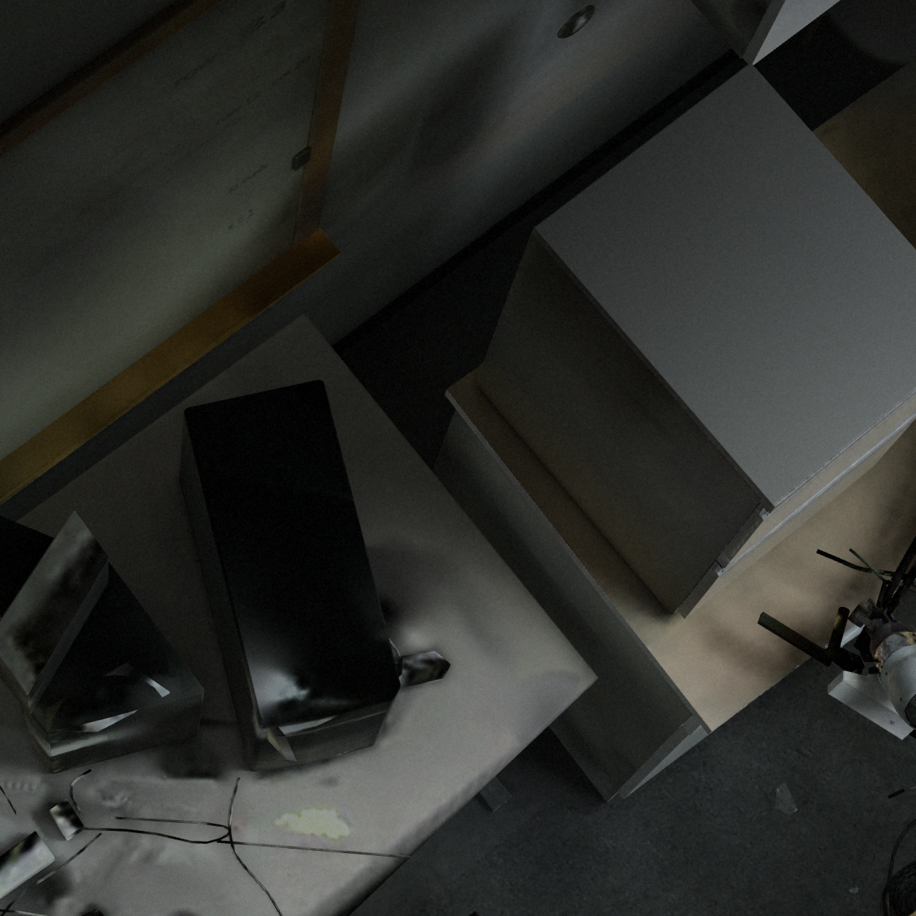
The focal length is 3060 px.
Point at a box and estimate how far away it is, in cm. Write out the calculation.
Location: (66, 590)
Edges: (5, 684), (92, 535)
Apparent span = √((92 − 5)² + (684 − 535)²) = 173 px
True span ≈ 23.7 cm
Depth = focal length × true span / apparent span = 3060 × 23.7 / 173 = 419.2 cm
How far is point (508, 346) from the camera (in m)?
4.325
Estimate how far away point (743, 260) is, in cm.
394.4
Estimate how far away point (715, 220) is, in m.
3.955
